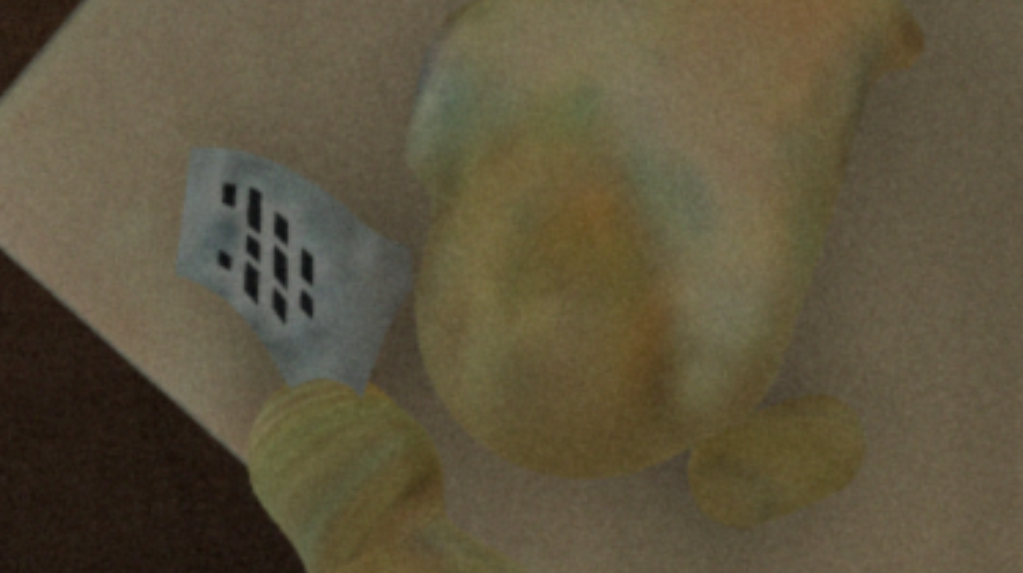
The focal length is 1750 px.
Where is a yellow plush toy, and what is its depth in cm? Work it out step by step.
Pixel: (687, 39)
Edges: (406, 161), (830, 221)
Apparent span = sqrt((830 - 406)^2 + (221 - 161)^2) = 428 px
Actual span ≈ 3.0 cm
Distance = focal length * actual span / apparent span = 1750 * 3.0 / 428 = 12.3 cm
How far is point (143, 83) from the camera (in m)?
0.170
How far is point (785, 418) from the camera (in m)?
0.140
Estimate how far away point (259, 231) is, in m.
0.136
